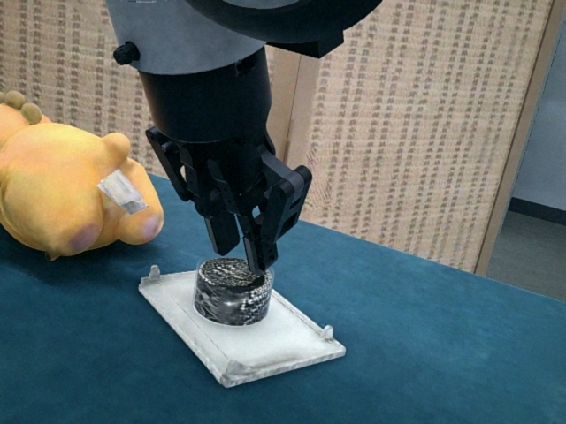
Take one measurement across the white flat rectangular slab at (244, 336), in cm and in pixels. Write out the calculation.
True size ~ 12.6 cm
Edges: (163, 318), (335, 357)
Size in the image = sqrt((335 - 163)**2 + (357 - 318)**2) = 176 px
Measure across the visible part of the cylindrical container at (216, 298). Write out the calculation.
True size ~ 5.6 cm
Edges: (194, 284), (270, 295)
Size in the image = sqrt((270 - 194)**2 + (295 - 284)**2) = 77 px
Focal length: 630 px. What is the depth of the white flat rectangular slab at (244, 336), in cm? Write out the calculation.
Distance from the camera = focal length * true size / size in the image = 630 * 12.6 / 176 = 45.1 cm
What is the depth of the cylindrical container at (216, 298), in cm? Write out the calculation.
Distance from the camera = focal length * true size / size in the image = 630 * 5.6 / 77 = 45.8 cm
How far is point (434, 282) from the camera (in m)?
0.598
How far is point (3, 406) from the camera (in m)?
0.347
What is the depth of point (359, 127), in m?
0.918
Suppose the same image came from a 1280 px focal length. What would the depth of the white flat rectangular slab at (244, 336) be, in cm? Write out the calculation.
Distance from the camera = focal length * true size / size in the image = 1280 * 12.6 / 176 = 91.6 cm
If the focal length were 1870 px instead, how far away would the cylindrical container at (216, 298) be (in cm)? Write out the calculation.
Distance from the camera = focal length * true size / size in the image = 1870 * 5.6 / 77 = 136.0 cm
